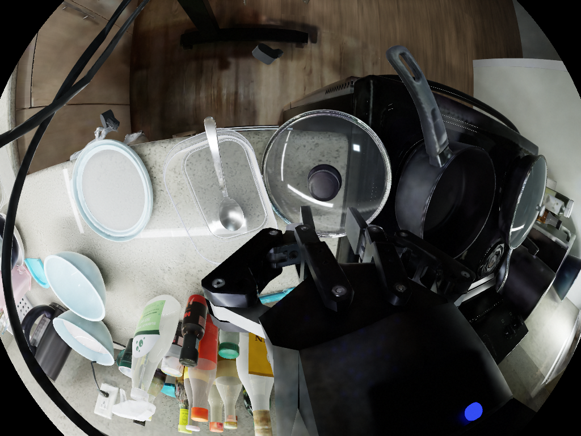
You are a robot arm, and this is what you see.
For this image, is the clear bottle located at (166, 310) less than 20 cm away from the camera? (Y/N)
N.
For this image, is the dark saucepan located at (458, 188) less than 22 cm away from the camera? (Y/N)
N.
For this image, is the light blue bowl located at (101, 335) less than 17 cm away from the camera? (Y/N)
N.
